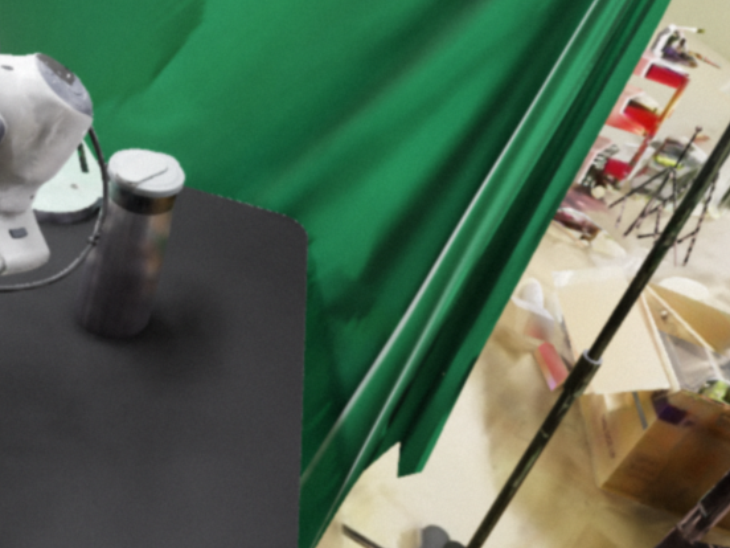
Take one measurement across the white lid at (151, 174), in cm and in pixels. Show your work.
Real size ≈ 8.5 cm
Edge pixels: (108, 165), (183, 181)
Apparent size = √((183 - 108)² + (181 - 165)²) = 77 px
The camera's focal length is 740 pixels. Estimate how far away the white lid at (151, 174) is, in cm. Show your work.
Depth = focal length · real size / apparent size = 740 · 8.5 / 77 = 81.7 cm
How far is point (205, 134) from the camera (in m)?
1.323
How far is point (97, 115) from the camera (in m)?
1.455
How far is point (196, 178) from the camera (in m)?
1.366
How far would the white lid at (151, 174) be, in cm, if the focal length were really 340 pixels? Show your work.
Depth = focal length · real size / apparent size = 340 · 8.5 / 77 = 37.5 cm
